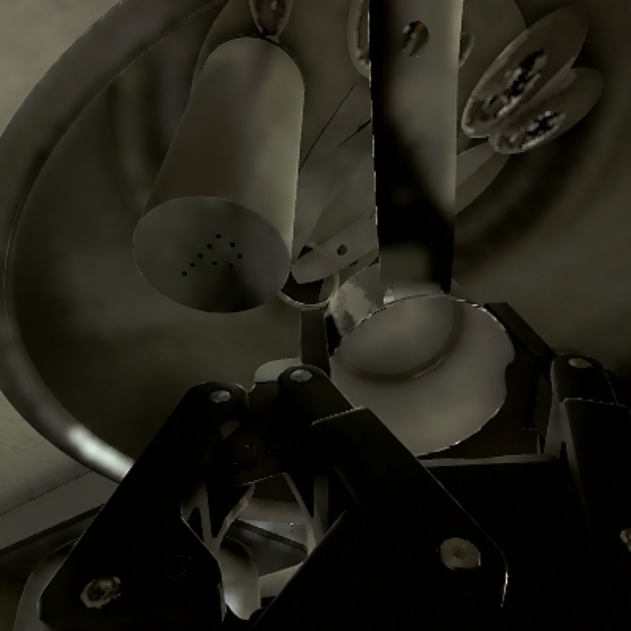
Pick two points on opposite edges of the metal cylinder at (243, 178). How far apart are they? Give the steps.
Real span ≈ 2.9 cm
Edges: (169, 148), (294, 200)
Span in the image = √((294 - 169)² + (200 - 148)²) = 135 px
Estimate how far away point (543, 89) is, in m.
0.165
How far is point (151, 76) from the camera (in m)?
0.161
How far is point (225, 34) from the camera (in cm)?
15.7
